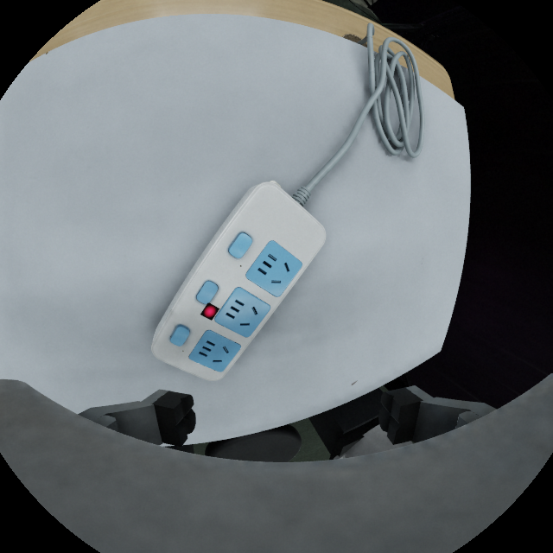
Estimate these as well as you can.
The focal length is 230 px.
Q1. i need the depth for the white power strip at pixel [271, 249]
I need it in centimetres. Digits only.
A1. 17

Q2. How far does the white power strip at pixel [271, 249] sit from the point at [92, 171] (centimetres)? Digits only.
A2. 16

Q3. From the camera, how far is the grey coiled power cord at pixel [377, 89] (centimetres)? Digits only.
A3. 16

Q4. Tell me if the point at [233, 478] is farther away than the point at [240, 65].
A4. no

